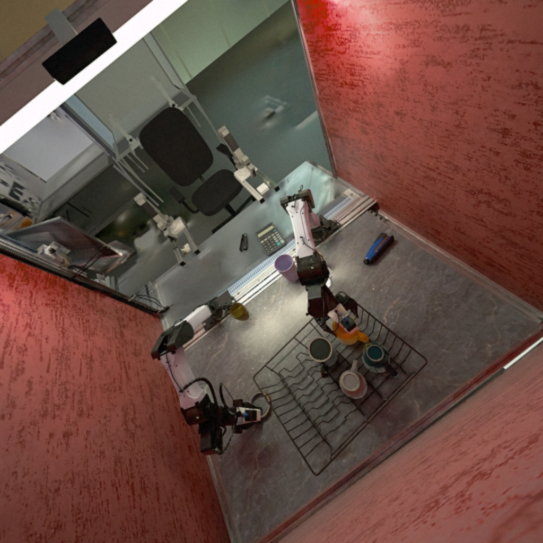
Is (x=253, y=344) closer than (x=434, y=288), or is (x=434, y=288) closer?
(x=434, y=288)

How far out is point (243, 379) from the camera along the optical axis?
97.6 cm

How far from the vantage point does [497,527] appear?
0.445ft

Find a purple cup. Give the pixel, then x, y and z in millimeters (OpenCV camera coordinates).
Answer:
(286, 266), at (69, -21, 1102)

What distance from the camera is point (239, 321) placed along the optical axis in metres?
1.117

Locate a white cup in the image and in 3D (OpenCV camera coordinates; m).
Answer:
(352,390), at (0.236, 0.344, 0.696)

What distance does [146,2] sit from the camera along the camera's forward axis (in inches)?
23.79

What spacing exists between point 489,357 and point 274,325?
0.711 m

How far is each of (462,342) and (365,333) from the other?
0.284 m

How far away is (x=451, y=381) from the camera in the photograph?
2.368 ft

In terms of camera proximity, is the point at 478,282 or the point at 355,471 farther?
the point at 478,282

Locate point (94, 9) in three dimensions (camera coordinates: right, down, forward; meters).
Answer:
(-0.426, -0.628, 0.576)

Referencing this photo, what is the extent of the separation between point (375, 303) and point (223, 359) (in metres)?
0.679

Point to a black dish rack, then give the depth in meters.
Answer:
[395,393], 0.665 meters

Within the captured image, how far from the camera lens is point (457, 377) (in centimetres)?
72.1

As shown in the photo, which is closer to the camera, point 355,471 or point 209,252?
point 355,471

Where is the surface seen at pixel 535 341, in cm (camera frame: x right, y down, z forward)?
(77.4, 20.4, 70.2)

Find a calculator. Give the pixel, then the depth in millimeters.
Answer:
(269,243), 1240 millimeters

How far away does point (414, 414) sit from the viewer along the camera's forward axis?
0.718 metres

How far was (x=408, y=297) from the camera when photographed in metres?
0.880

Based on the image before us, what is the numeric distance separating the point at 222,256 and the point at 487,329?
3.814ft
